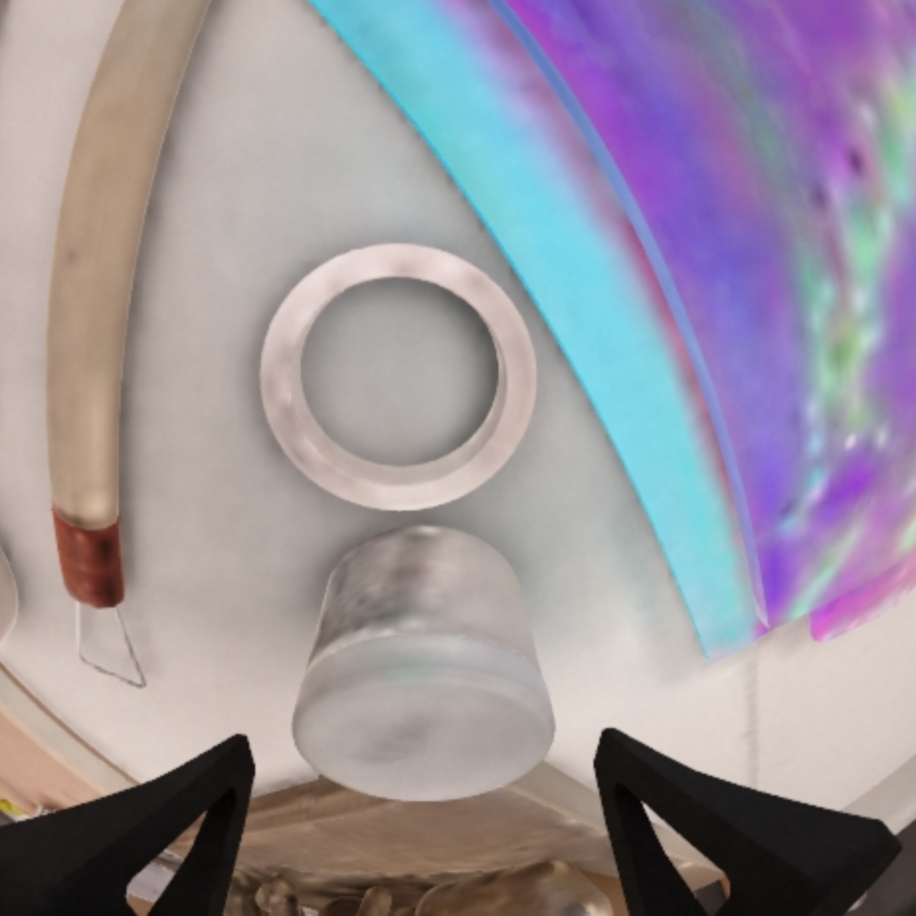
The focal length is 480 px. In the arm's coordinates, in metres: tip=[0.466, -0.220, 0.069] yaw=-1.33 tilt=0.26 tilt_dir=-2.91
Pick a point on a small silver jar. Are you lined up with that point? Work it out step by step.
Small silver jar: pixel (396, 566)
Where the gripper would land: (423, 627)
Offset right in the picture ≈ -0.007 m
Offset up in the picture ≈ 0.040 m
Picture right, in the arm's axes = (cos(yaw), sin(yaw)) = (cos(-1.33), sin(-1.33)) = (0.238, -0.971)
Picture up, in the arm's axes = (-sin(yaw), cos(yaw)) = (0.971, 0.238)
Move = offset right × picture right + offset up × picture up = -0.007 × (0.238, -0.971) + 0.040 × (0.971, 0.238) = (0.037, 0.016) m
Target = tip + move = (0.466, -0.220) + (0.037, 0.016) = (0.503, -0.204) m
Length of the move = √(0.037² + 0.016²) = 0.040 m
Lined up (within 0.02 m)? 0.040 ≥ 0.02, so no
